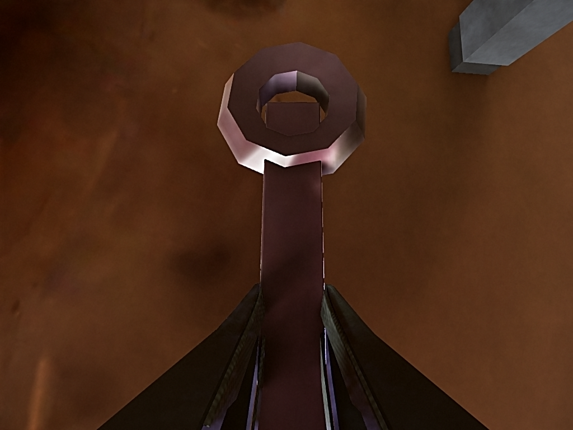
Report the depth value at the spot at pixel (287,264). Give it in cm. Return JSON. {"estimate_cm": 9.2}
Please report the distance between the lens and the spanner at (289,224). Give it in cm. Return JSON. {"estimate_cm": 9.6}
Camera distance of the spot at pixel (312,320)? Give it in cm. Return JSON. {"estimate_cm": 8.8}
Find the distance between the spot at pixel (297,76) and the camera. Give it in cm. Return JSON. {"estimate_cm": 11.5}
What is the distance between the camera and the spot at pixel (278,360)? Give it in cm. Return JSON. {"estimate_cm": 8.5}
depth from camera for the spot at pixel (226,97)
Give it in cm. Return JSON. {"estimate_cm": 10.8}
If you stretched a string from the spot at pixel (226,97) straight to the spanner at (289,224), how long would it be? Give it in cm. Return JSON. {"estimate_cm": 6.6}
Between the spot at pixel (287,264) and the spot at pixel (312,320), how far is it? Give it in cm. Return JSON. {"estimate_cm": 2.2}
